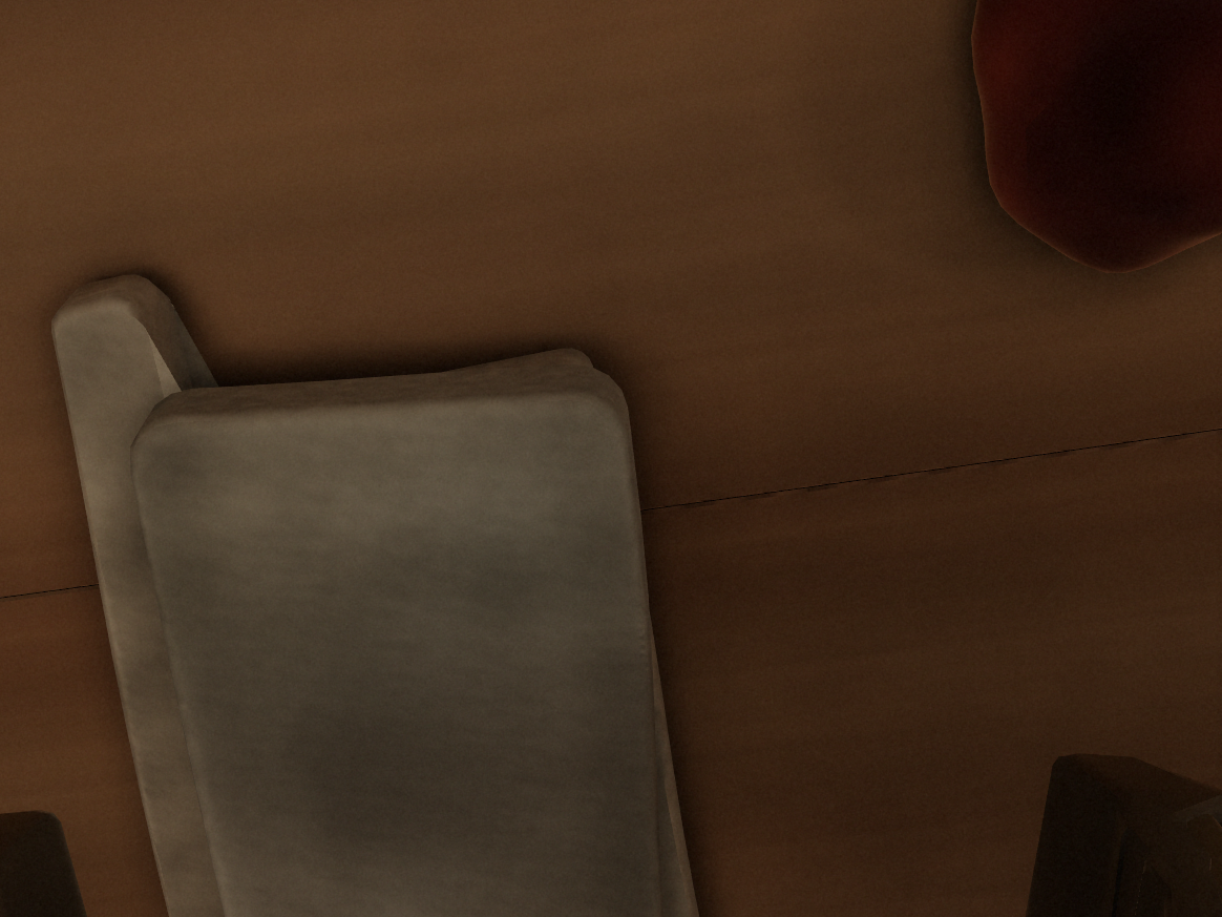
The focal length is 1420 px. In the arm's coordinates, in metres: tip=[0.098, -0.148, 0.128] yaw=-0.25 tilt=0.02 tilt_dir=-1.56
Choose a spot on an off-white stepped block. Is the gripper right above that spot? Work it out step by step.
Off-white stepped block: pixel (438, 770)
Spot straight below the gripper: (536, 690)
Error right in the image ≈ -0.012 m
Error up in the image ≈ -0.011 m
Image right, in the arm's axes = (cos(yaw), sin(yaw)) = (cos(-0.25), sin(-0.25)) = (0.969, -0.247)
Image up, in the arm's axes = (-sin(yaw), cos(yaw)) = (0.247, 0.969)
Move = error right × image right + error up × image up = -0.012 × (0.969, -0.247) + (-0.011) × (0.247, 0.969) = (-0.014, -0.008) m
Target = tip + move = (0.098, -0.148) + (-0.014, -0.008) = (0.084, -0.156) m
Length of the move = √((-0.014)² + (-0.008)²) = 0.016 m
Lined up (within 0.02 m)? 0.016 < 0.02, so yes
